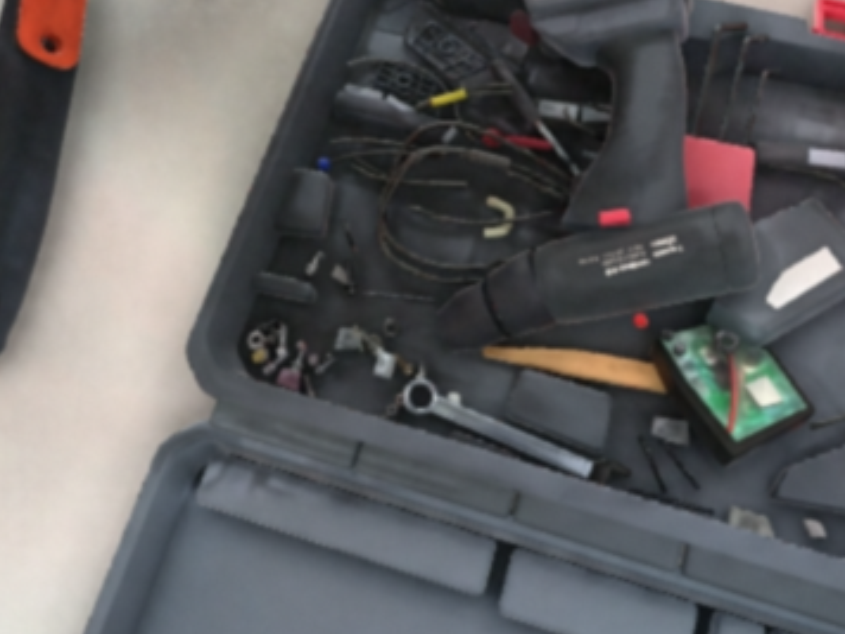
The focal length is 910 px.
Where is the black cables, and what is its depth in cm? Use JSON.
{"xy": [383, 238], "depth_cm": 56.9}
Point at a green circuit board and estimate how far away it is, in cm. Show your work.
Location: (763, 400)
Endpoints: (686, 328), (772, 443)
Span in pixels = sqrt((772 - 686)^2 + (443 - 328)^2) = 144 px
Actual span: about 7.6 cm
Distance = focal length * actual span / span in pixels = 910 * 7.6 / 144 = 48.0 cm
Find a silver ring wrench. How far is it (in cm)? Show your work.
Location: (509, 435)
Endpoints: (404, 389), (607, 476)
Span in pixels = sqrt((607 - 404)^2 + (476 - 389)^2) = 221 px
Actual span: about 12.6 cm
Distance = focal length * actual span / span in pixels = 910 * 12.6 / 221 = 51.9 cm
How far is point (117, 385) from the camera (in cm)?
57.0
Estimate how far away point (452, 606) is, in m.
0.502
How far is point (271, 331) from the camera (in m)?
0.564
